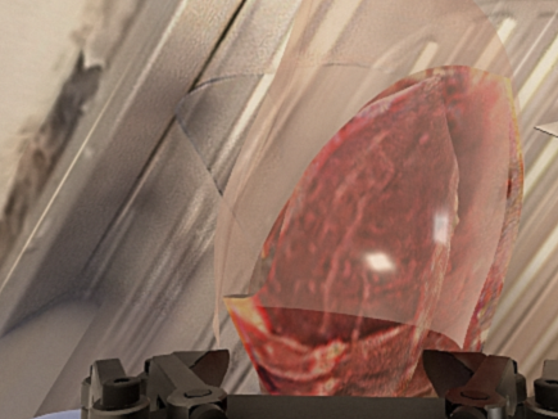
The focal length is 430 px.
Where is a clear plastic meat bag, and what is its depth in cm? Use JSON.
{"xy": [323, 222], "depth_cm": 15.8}
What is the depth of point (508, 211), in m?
0.193
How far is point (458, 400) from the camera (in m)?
0.077
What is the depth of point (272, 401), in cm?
9.4
